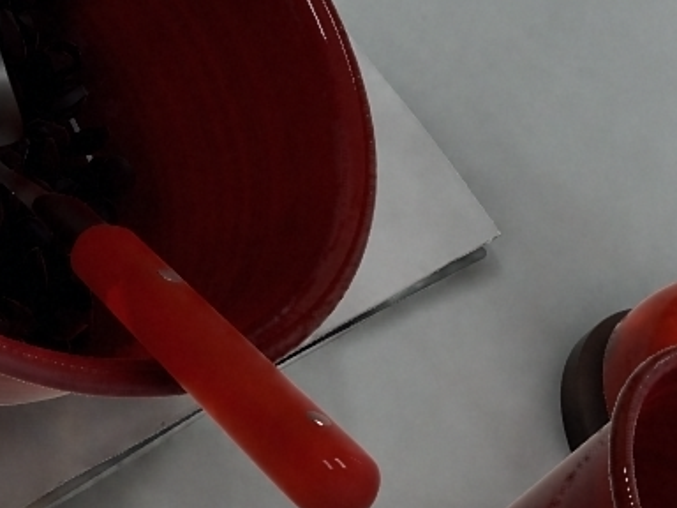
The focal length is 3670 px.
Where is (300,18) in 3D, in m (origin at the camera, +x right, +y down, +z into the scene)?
(-0.007, -0.046, 0.722)

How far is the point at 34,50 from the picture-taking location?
28.78 inches

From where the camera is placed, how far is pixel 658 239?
2.796 feet

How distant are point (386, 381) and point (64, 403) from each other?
0.092m

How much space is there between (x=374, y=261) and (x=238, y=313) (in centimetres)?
10.3

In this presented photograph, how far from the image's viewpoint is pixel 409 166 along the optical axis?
80.1cm

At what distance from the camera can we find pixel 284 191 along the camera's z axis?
0.707 meters

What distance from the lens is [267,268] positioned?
0.692 meters

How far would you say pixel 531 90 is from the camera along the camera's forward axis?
0.854 metres

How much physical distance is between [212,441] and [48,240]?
0.055 metres

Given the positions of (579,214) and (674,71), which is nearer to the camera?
(579,214)

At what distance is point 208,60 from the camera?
731mm

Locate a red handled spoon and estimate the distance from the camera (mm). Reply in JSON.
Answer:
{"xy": [311, 452], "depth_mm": 599}

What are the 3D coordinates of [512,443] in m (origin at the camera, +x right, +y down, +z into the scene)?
(0.037, 0.040, 0.781)

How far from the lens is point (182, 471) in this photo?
2.350ft

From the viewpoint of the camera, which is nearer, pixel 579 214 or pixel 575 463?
pixel 575 463

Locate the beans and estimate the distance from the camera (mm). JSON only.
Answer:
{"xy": [52, 143], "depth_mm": 716}
